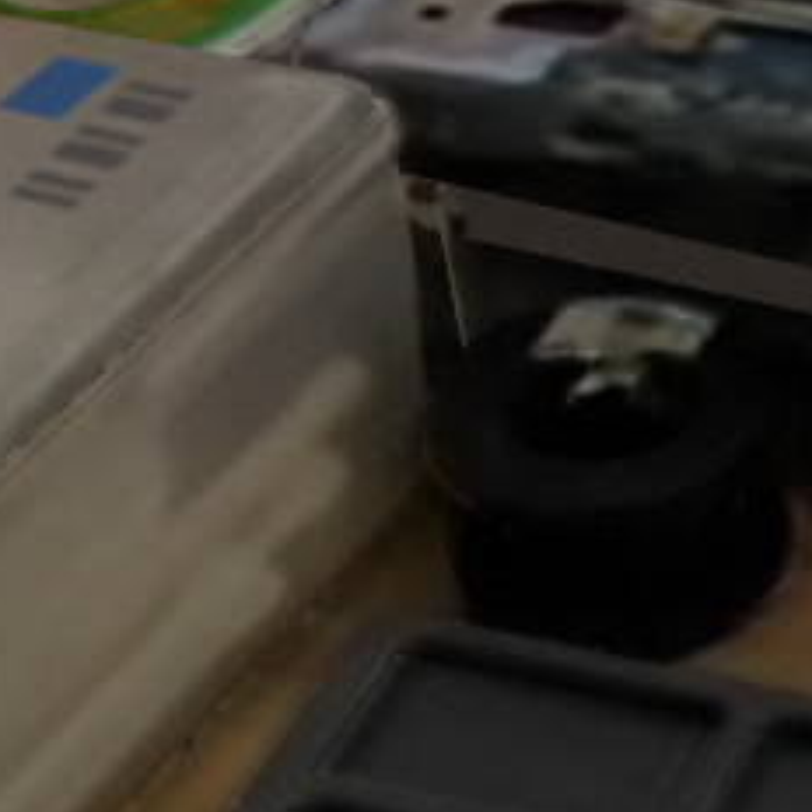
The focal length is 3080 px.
width of the black plastic spool located at (617,446)?
(1) 0.03 m (2) 0.06 m
1
how far away is the black plastic spool located at (617,446) from the camera in this shot
(1) 0.29 m (2) 0.15 m
1
